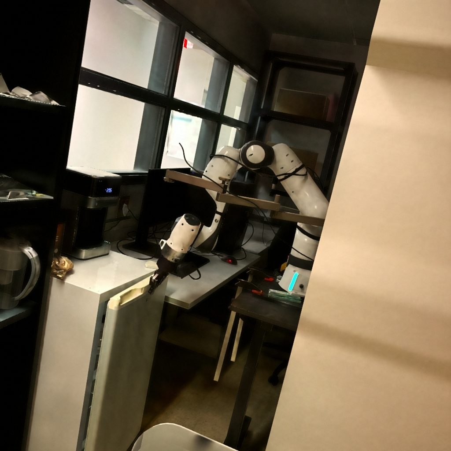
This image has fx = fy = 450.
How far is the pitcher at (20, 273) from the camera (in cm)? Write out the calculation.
Real size ≈ 19.4 cm
Opposite edges: (20, 245), (20, 299)
Size in the image = 299 - 245 = 54 px
Depth = focal length · real size / size in the image = 450 · 19.4 / 54 = 161.7 cm
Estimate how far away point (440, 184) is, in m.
0.774
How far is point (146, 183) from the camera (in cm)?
237.1
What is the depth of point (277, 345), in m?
3.108
